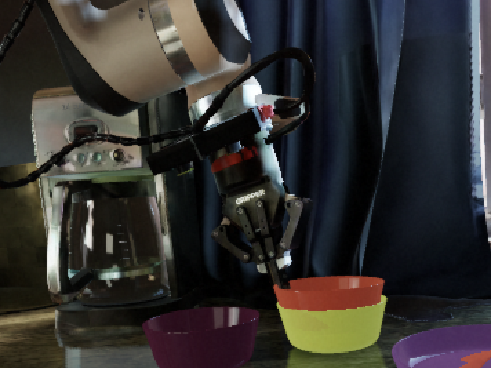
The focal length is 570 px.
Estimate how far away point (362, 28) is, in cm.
83.3
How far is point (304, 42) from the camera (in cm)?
88.7
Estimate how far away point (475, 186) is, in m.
0.756
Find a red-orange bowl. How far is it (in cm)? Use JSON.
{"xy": [316, 292], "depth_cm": 56.3}
